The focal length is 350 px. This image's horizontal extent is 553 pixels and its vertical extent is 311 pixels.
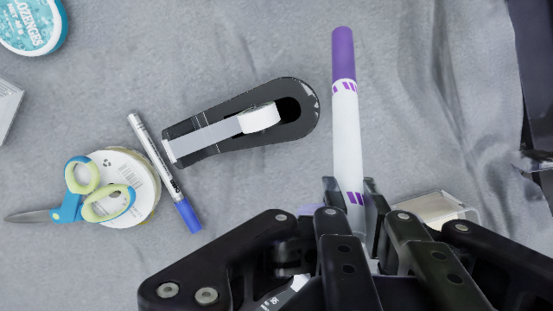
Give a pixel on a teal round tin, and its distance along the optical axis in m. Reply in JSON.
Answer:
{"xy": [63, 18], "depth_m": 0.363}

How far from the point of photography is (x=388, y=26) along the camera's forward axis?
36.8cm

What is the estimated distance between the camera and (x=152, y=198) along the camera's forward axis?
40.9 centimetres

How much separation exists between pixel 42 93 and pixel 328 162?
1.124ft

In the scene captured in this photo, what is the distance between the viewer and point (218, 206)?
1.422ft

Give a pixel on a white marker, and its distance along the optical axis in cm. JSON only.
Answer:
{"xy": [349, 149], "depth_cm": 16.7}

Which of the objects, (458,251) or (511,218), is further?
(511,218)

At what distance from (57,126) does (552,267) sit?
1.528 ft

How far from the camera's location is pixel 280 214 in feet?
0.400

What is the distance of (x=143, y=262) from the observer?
18.15 inches

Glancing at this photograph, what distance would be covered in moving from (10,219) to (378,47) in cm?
49.8

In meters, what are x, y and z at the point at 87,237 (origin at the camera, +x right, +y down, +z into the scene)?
(-0.248, 0.107, 0.454)

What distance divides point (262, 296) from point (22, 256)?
1.624 ft

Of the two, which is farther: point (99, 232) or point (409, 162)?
point (99, 232)

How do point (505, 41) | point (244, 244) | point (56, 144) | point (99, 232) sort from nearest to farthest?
point (244, 244) < point (505, 41) < point (56, 144) < point (99, 232)

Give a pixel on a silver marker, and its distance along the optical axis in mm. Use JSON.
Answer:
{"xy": [140, 130], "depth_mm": 396}

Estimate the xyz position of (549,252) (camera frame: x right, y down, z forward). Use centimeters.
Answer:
(34.5, 12.3, 43.8)

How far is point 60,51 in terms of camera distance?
0.384 meters

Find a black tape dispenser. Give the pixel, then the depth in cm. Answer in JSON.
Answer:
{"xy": [293, 105], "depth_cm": 37.9}

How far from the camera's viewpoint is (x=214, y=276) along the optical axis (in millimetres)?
89

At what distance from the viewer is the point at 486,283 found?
0.118 m
